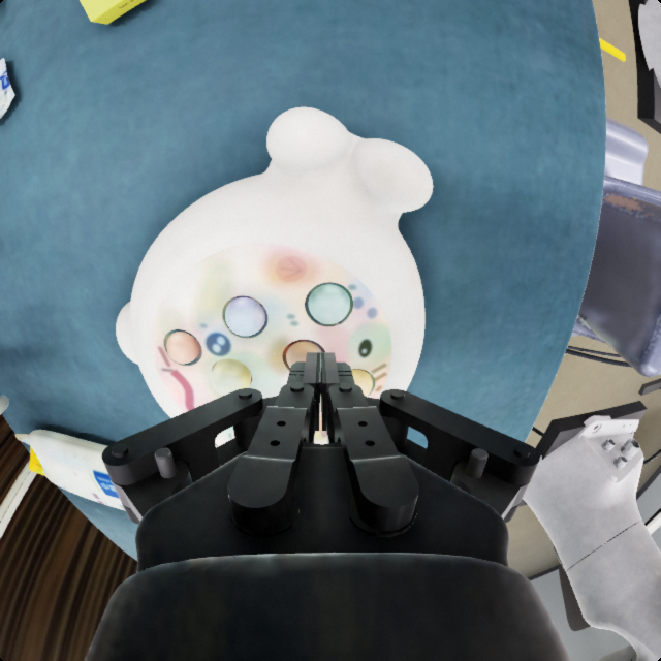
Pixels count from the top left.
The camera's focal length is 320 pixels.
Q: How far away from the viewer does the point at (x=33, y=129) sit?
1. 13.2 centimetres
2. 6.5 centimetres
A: 1.
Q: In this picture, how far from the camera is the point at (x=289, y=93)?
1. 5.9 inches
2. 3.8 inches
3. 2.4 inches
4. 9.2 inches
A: 1.
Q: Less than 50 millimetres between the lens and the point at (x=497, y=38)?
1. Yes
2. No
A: 2.
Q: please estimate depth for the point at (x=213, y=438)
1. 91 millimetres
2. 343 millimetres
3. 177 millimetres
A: 1.
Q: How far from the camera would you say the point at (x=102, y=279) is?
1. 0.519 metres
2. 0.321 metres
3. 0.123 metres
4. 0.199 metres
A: 4.
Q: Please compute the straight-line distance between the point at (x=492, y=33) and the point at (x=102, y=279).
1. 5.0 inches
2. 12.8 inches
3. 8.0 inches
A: 2.
